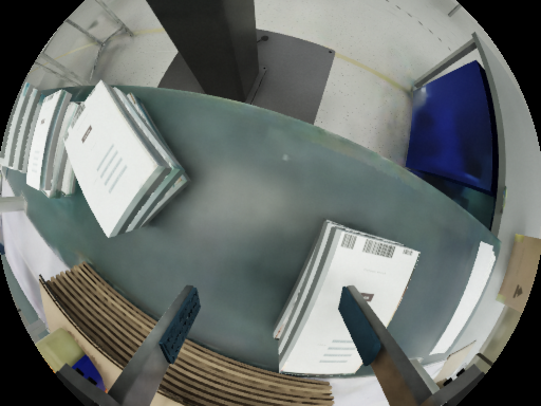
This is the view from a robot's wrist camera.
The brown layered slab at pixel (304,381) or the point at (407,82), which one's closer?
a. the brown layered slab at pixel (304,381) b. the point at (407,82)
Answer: a.
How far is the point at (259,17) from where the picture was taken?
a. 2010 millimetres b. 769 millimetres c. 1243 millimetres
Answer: b.
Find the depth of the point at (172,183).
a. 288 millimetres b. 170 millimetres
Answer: b.
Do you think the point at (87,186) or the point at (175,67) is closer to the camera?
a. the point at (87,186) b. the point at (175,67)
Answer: a.
